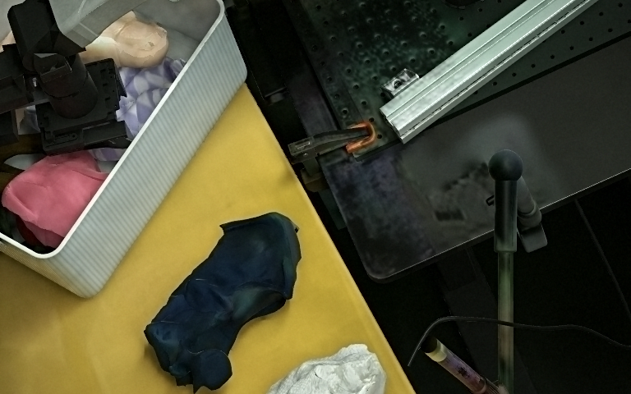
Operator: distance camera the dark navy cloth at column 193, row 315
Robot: About 2.33 m.
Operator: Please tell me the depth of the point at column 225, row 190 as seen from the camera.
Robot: About 2.45 m.
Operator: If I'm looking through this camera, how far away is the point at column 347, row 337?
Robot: About 2.34 m.
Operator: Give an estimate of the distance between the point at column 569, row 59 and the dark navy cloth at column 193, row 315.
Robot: About 0.55 m.
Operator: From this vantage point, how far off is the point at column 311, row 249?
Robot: About 2.39 m.
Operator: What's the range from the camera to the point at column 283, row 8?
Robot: About 2.53 m.
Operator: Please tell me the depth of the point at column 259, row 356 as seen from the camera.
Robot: About 2.35 m.
